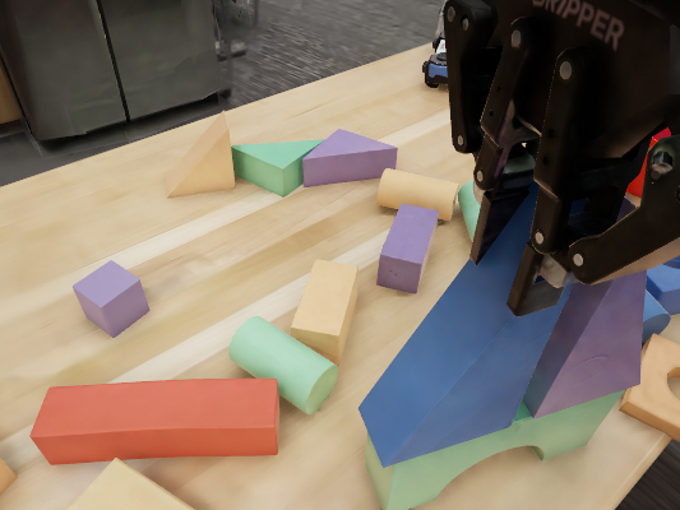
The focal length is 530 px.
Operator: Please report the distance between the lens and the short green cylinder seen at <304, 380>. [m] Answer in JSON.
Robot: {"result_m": 0.363}
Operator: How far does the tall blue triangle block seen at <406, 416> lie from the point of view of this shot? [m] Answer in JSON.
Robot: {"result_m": 0.259}
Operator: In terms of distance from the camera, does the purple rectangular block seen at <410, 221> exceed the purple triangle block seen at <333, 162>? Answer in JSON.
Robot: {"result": false}
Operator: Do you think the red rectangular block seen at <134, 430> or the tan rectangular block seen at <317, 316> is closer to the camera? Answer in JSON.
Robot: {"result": "red rectangular block"}
